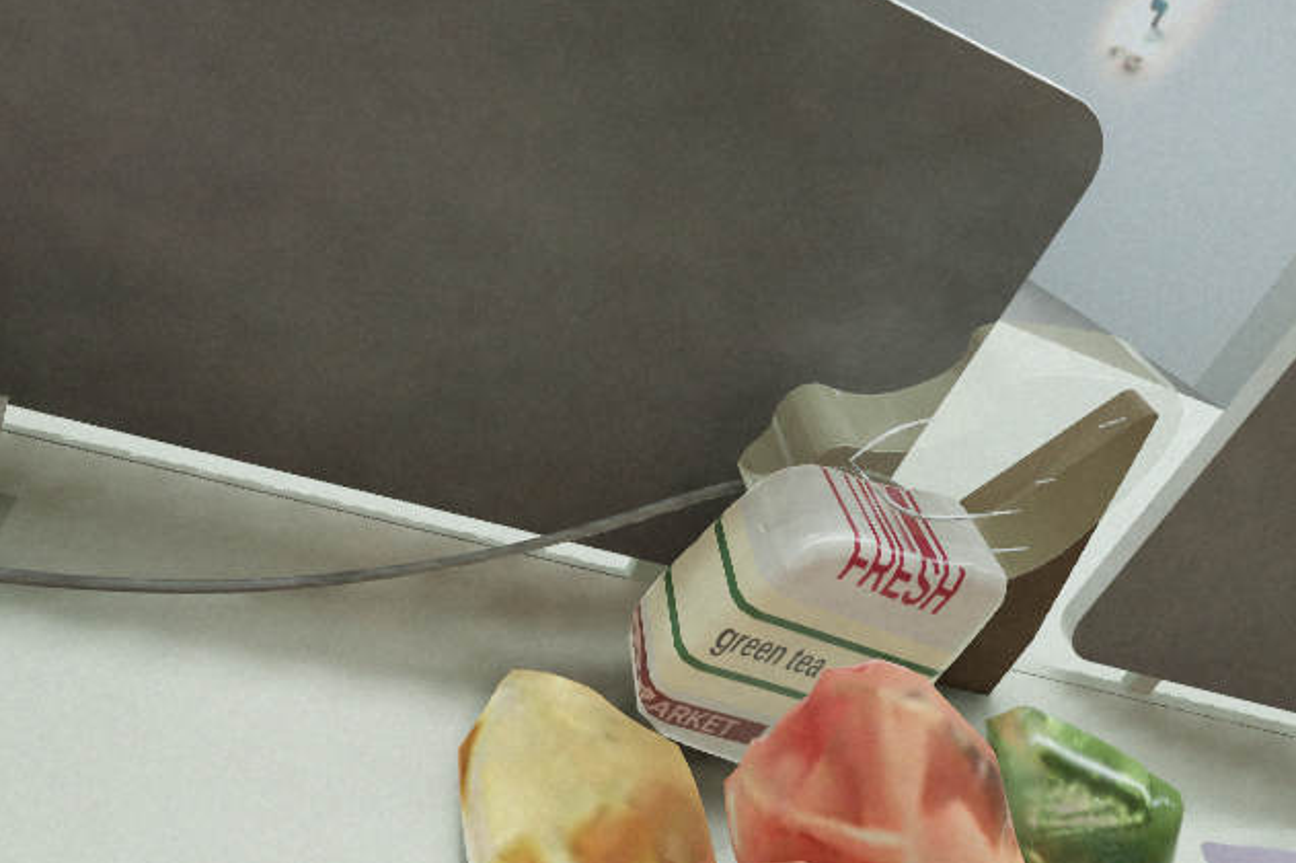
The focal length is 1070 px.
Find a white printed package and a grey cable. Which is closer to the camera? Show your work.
White printed package: at (859, 537), depth ≈ 46.6 cm
Grey cable: at (678, 500), depth ≈ 53.0 cm
Compare the depths: 46.6 < 53.0
Answer: white printed package
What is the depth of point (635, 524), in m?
0.584
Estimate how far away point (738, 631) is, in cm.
46.6
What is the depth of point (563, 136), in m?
0.461
